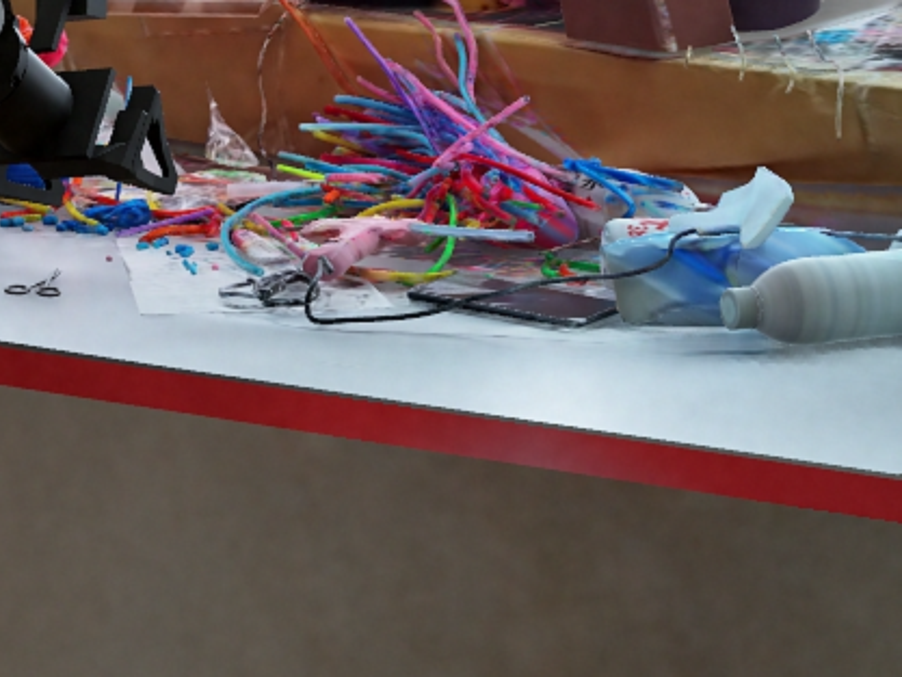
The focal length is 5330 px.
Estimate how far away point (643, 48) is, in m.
4.15
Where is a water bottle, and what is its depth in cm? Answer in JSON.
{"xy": [794, 297], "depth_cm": 372.1}
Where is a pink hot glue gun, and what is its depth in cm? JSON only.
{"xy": [336, 241], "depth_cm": 392.1}
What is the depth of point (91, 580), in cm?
463.5
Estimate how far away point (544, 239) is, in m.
4.03
